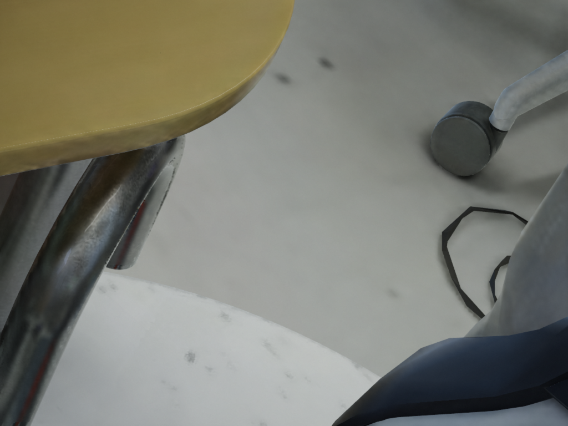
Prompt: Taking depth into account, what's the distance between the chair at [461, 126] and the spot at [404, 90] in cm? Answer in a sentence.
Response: A string stretched from the chair at [461, 126] to the spot at [404, 90] would measure 14 cm.

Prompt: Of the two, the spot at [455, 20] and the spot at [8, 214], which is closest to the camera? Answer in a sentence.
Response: In the depth comparison of the spot at [455, 20] and the spot at [8, 214], the closer one is the spot at [8, 214].

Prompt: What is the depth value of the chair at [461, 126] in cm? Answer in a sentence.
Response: Judging by eye, the chair at [461, 126] is 209 cm from the camera.

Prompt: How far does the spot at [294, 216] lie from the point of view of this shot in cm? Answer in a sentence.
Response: Measured from the camera, the spot at [294, 216] is 195 cm away.

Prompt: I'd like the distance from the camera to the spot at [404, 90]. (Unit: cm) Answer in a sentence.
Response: The spot at [404, 90] appears at a camera distance of 221 cm.

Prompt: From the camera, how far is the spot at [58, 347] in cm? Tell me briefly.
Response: The camera depth at the spot at [58, 347] is 59 cm.

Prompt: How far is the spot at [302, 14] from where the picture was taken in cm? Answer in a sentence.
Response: The spot at [302, 14] lies at roughly 225 cm from the camera.

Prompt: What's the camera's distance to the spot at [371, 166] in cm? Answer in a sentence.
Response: Relative to the camera, the spot at [371, 166] sits at a depth of 207 cm.

